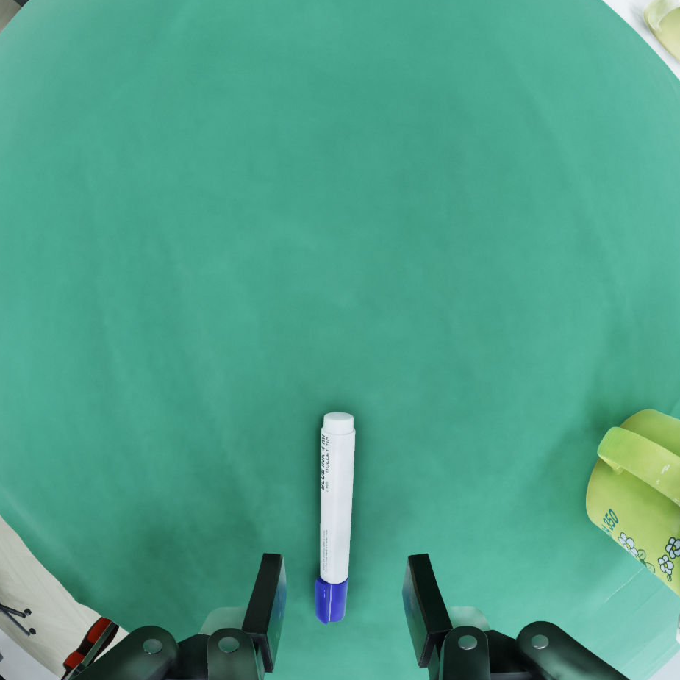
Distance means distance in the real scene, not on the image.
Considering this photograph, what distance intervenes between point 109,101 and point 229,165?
0.291 feet

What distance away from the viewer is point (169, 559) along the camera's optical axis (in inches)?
6.28

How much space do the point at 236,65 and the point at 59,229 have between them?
0.425 feet

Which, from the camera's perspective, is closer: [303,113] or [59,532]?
[303,113]

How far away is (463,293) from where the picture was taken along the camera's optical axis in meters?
0.146

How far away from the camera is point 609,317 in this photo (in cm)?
14.8

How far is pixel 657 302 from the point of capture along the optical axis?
0.478 ft

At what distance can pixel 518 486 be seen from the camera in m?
0.156

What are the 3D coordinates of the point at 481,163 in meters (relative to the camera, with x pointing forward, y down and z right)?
(0.141, -0.086, 0.069)

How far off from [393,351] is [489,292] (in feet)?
0.172

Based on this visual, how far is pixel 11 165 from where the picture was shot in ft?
0.399

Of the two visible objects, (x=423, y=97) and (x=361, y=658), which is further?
(x=361, y=658)

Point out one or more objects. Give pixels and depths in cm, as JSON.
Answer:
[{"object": "white marker", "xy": [331, 520], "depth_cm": 14.2}]

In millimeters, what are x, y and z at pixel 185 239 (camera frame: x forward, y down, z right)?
(137, -45, -69)

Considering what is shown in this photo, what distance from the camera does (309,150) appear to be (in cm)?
14.0

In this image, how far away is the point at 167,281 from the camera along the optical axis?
5.48 inches

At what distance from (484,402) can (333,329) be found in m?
0.080
